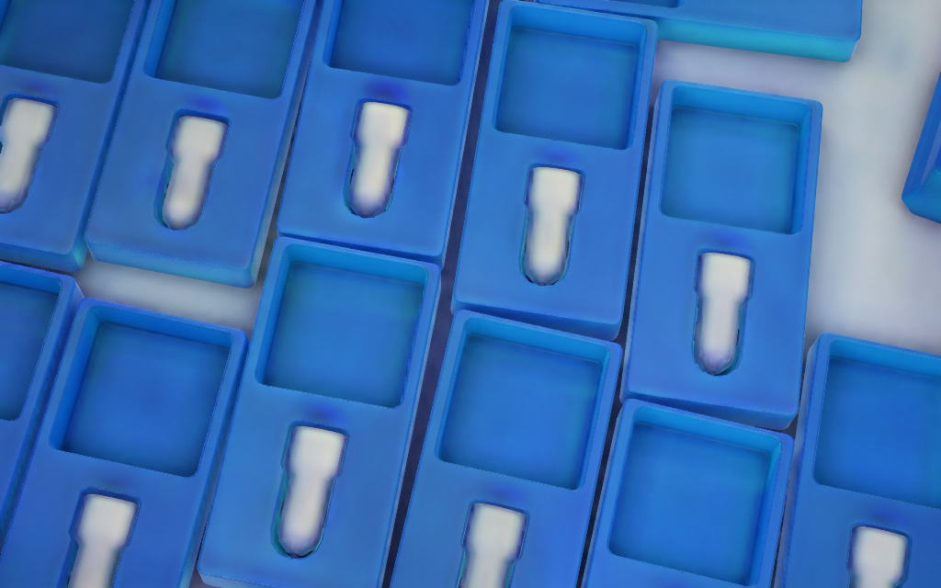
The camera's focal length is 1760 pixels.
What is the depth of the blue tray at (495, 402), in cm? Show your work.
Real span ≈ 7.9 cm
Edges: (422, 447), (596, 485)
Apparent span = √((596 − 422)² + (485 − 447)²) = 178 px
Distance = focal length × real span / apparent span = 1760 × 7.9 / 178 = 78.1 cm
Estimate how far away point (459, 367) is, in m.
0.821
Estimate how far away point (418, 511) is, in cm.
77.6
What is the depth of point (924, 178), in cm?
83.0
